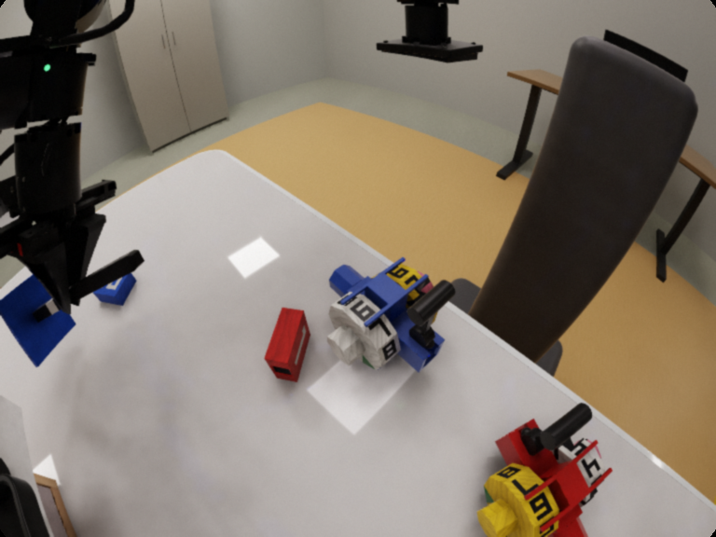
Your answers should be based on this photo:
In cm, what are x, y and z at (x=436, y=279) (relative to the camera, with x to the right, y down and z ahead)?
(33.9, 4.6, 128.3)

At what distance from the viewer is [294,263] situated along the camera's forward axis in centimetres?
33.3

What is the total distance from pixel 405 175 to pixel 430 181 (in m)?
0.16

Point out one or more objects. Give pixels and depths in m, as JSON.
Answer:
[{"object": "red block", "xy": [288, 350], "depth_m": 0.219}]

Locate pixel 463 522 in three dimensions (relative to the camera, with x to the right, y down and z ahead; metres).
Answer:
(0.078, 0.186, 0.160)

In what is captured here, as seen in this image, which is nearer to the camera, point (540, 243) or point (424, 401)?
point (424, 401)

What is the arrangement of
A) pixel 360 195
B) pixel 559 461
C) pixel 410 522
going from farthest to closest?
1. pixel 360 195
2. pixel 410 522
3. pixel 559 461

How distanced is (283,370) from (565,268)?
39.7 centimetres

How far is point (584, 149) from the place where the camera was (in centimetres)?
27.9

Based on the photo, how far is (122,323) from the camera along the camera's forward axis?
27.4cm

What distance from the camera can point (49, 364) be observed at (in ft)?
0.74

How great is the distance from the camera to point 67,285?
164mm

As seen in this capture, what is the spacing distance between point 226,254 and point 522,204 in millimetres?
407

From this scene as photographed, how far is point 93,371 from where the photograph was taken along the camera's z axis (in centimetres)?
23.1

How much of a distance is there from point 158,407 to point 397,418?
21.4 centimetres

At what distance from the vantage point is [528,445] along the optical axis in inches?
6.02

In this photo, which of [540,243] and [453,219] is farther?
[453,219]

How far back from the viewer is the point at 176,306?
29.3cm
